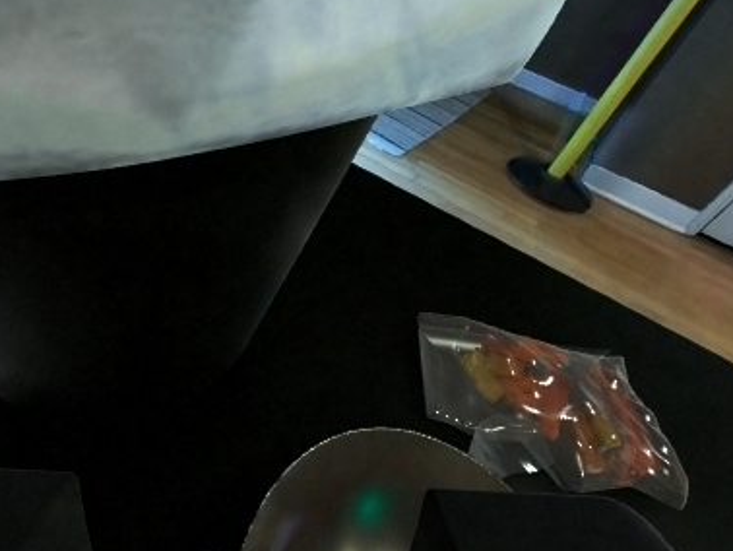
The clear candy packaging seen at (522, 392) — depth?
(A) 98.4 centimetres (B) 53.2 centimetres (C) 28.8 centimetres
(C)
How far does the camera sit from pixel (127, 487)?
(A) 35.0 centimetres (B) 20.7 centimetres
(B)
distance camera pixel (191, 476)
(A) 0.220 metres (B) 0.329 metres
(A)
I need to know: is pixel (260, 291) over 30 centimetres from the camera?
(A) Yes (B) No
(B)
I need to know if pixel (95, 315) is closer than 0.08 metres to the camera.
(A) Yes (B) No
(B)
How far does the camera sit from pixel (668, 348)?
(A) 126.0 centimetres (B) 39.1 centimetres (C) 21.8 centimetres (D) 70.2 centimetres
(B)
